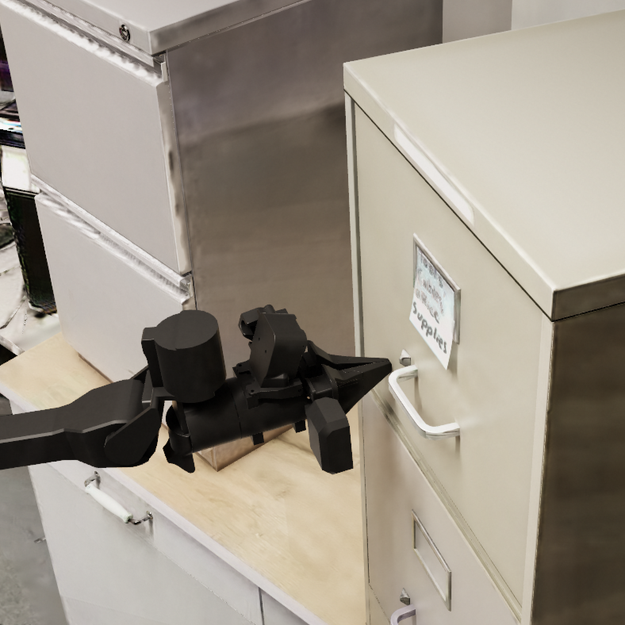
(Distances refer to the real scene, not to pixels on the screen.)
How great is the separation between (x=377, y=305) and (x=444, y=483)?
0.180 metres

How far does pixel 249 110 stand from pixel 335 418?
58.7 cm

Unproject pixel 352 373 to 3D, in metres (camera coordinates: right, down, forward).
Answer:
(0.037, 0.057, 1.164)

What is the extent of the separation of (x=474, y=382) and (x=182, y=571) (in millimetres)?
1004

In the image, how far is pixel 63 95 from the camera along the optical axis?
164.8cm

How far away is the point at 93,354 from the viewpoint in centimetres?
194.1

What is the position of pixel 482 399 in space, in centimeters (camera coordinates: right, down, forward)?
(13.3, 6.8, 98.6)

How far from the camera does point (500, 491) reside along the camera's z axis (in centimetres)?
99.6

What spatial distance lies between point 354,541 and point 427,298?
725 mm

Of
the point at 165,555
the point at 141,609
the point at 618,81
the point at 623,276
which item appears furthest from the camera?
the point at 141,609

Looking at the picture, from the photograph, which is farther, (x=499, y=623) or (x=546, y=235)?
(x=499, y=623)

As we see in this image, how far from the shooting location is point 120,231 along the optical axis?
1686 millimetres

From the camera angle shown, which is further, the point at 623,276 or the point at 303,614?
the point at 303,614

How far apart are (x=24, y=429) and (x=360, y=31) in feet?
2.433

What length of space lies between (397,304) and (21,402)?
1.023 m

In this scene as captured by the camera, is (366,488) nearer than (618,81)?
No

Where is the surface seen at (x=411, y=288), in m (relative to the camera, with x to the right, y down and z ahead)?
(0.085, -0.021, 1.084)

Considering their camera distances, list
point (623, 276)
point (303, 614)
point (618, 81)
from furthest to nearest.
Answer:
point (303, 614) → point (618, 81) → point (623, 276)

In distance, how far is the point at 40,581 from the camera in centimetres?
284.8

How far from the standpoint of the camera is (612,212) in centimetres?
88.0

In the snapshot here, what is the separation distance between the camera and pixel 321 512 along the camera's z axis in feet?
5.696

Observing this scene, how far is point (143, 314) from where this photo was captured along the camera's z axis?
1730mm

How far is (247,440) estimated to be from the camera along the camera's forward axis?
1.826 metres
